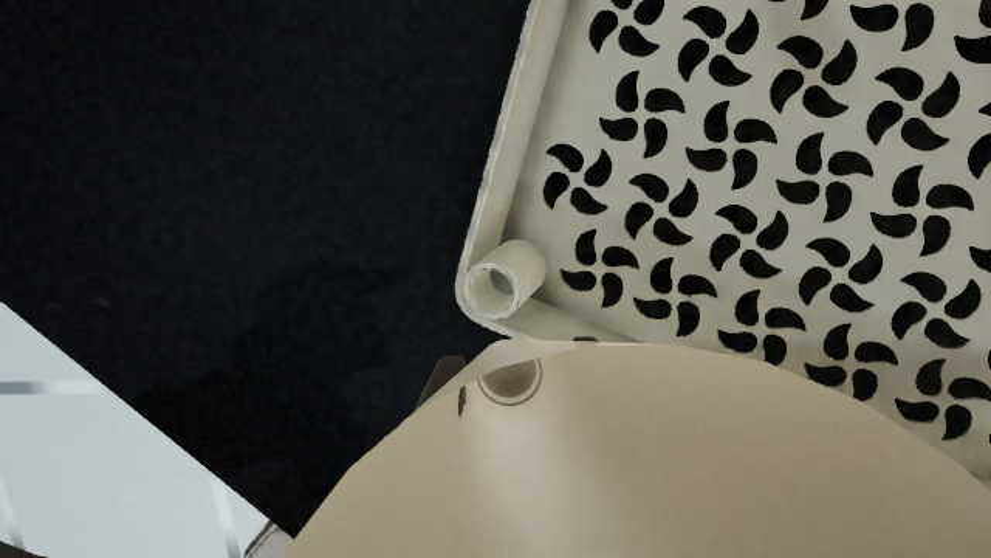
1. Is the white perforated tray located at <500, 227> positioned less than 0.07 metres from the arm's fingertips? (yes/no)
no
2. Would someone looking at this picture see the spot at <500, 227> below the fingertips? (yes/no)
no
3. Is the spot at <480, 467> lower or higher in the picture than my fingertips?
lower
